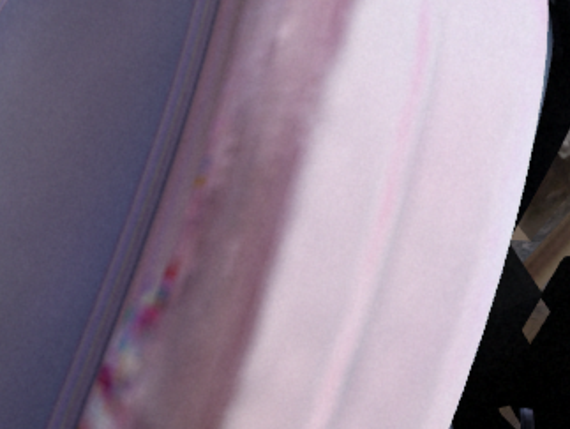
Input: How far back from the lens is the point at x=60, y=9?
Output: 9.9 centimetres.
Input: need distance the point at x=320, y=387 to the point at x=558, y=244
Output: 73.7 centimetres.
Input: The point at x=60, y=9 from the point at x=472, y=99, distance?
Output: 5.1 centimetres.
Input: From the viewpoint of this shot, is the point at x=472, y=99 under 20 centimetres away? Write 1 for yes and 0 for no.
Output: 1
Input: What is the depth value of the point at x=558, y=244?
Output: 76.5 centimetres.
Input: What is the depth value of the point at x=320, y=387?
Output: 6.0 centimetres.
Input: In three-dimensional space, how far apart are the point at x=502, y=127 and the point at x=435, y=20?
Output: 0.9 centimetres.
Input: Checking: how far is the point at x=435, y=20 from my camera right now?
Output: 6.5 centimetres.
